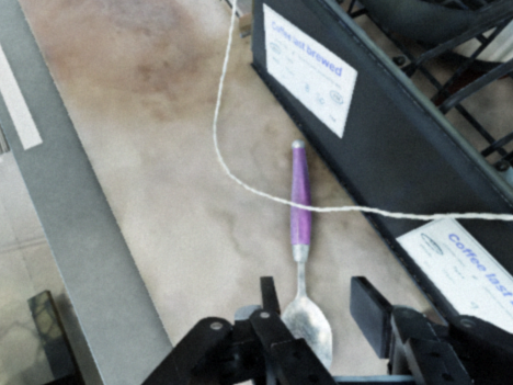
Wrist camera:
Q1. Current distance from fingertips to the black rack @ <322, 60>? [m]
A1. 0.14 m

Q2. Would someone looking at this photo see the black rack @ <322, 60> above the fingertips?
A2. Yes

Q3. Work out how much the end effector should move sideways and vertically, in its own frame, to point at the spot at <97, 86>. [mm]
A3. Left: 165 mm, then up: 134 mm

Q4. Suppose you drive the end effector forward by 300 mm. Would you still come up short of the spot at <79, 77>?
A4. No

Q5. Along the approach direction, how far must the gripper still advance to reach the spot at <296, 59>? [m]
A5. 0.06 m

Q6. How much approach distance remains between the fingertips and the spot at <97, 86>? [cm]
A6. 12 cm

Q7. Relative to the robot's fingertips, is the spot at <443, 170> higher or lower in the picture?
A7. Higher

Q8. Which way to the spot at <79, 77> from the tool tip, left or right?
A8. Left

